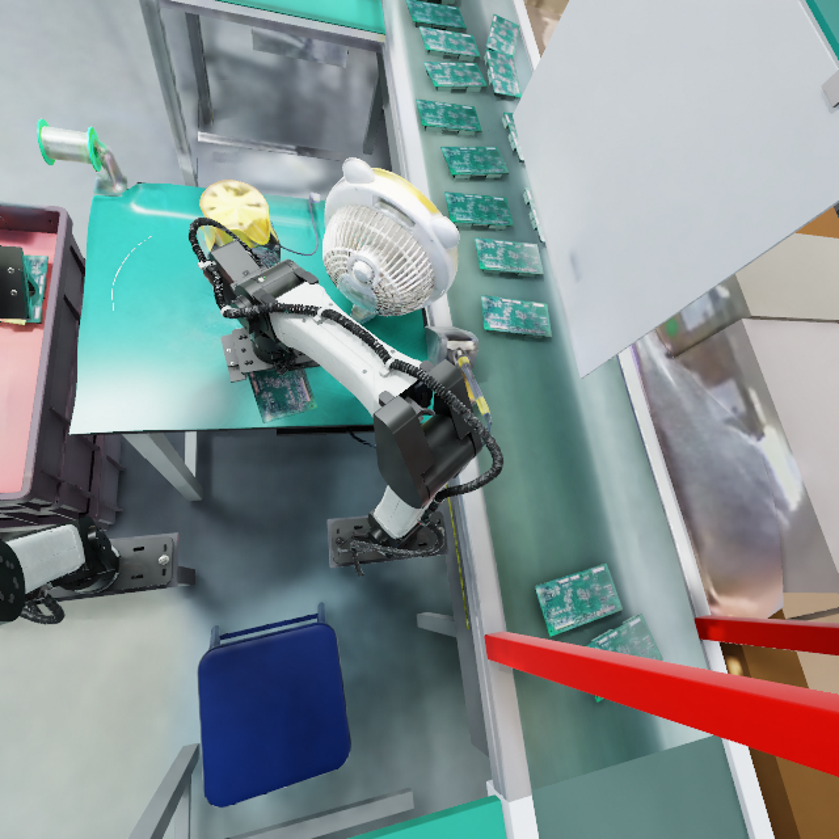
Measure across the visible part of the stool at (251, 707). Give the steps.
Physical size ≈ 27.9 cm
Endpoints: (199, 714), (344, 695)
Apparent size = √((344 - 199)² + (714 - 695)²) = 146 px
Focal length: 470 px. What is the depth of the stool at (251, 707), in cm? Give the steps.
Depth = focal length · physical size / apparent size = 470 · 27.9 / 146 = 89.8 cm
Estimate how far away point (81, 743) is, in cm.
118.3
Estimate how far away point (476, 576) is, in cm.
83.0
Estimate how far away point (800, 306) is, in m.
0.969
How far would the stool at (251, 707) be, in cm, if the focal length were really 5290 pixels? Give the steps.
Depth = focal length · physical size / apparent size = 5290 · 27.9 / 146 = 1010.9 cm
